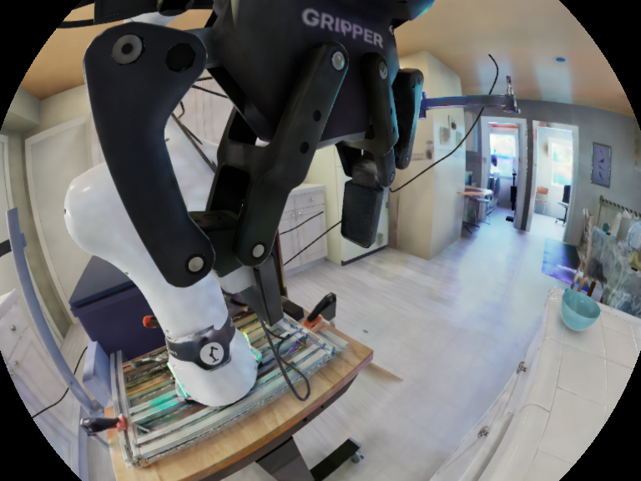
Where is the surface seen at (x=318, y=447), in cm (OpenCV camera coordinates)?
(-1.0, 97.5, 79.8)

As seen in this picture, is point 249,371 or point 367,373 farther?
point 367,373

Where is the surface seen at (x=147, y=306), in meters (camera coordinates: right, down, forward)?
(-0.408, 0.156, 0.429)

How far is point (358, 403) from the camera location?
1030 mm

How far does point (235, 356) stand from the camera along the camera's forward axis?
1.052 ft

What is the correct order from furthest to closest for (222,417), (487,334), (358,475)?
(487,334), (358,475), (222,417)

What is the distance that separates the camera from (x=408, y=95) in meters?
0.10

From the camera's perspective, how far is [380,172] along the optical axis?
0.11 m

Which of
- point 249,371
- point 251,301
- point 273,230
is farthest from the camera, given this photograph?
point 249,371

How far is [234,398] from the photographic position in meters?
0.31

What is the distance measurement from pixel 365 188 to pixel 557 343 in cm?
44.5

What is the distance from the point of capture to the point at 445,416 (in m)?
0.84

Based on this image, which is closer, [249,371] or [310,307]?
[249,371]

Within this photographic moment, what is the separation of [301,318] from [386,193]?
1.689 ft

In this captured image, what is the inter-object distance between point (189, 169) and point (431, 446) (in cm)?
133.3

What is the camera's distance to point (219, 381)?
293 millimetres

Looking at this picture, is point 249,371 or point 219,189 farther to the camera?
point 249,371

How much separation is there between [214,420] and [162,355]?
6.52 inches

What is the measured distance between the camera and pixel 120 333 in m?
0.38

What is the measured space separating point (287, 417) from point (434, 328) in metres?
1.53

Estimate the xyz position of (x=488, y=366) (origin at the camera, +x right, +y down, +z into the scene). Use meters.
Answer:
(1.070, 0.799, 1.062)

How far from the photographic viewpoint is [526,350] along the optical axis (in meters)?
1.06

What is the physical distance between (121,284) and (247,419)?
37.8 centimetres
